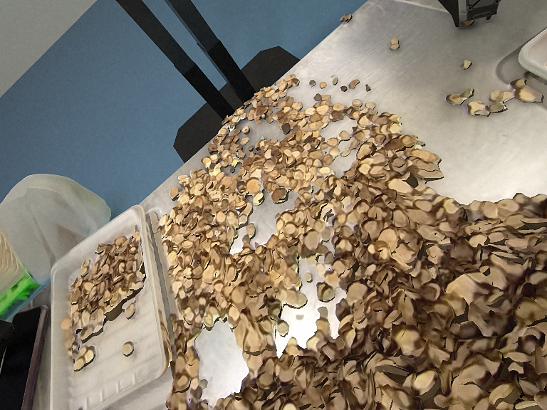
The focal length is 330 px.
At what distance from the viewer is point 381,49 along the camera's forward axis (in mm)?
480

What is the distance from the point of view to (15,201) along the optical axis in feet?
4.593

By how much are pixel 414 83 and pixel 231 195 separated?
0.938 ft

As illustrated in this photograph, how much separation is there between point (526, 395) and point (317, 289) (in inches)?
7.80

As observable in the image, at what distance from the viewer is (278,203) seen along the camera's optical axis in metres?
0.448

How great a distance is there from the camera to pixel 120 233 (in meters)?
0.546

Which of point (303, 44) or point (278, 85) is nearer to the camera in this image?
point (278, 85)

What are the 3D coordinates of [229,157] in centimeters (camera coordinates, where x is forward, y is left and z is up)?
(51.3, 6.8, 7.3)

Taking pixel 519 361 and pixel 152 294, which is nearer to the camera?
pixel 519 361

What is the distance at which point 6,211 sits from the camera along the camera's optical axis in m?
1.419

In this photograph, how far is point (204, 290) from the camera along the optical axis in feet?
1.436

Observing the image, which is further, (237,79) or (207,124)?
(207,124)

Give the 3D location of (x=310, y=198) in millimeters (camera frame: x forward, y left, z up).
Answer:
(427, -48, 9)

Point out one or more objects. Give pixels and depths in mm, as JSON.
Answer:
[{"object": "slices", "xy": [107, 272], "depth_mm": 510}]

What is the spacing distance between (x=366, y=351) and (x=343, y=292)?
0.225 ft

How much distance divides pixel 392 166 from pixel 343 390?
24.2 centimetres

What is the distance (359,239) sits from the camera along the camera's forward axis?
0.375 metres

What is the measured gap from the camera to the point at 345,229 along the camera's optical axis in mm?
388
